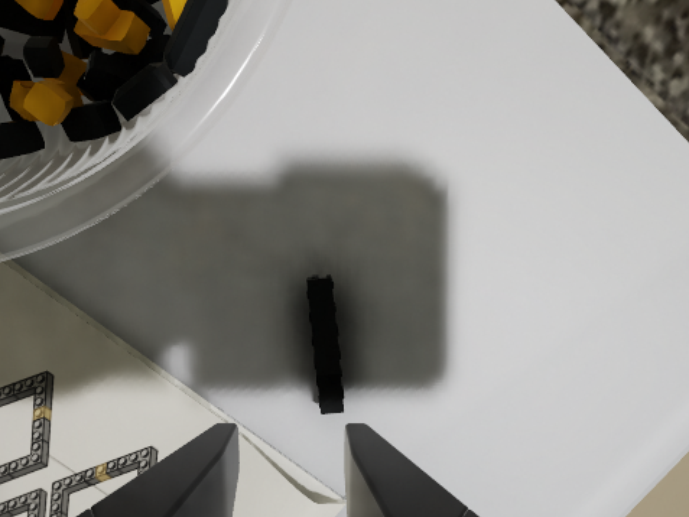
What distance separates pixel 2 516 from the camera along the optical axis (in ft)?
0.467

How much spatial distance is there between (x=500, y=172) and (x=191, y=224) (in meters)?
0.093

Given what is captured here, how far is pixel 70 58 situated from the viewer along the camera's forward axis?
124 mm

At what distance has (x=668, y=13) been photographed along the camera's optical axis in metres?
0.143

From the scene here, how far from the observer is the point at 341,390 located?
0.140m

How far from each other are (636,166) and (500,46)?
0.053m

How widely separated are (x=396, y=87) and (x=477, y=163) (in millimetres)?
32

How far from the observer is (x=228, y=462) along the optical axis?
79 millimetres

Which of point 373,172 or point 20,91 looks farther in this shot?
point 373,172

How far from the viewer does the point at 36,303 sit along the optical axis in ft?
0.444

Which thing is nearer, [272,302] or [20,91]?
[20,91]

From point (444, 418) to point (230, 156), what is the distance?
0.104m

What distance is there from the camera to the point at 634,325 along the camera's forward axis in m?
0.151

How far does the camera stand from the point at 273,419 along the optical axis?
147 mm

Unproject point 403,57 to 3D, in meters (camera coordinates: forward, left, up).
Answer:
(0.139, -0.017, 0.058)

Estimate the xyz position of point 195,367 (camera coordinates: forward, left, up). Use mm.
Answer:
(144, 46, -34)

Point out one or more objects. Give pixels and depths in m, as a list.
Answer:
- black bar (325,325): 0.133 m
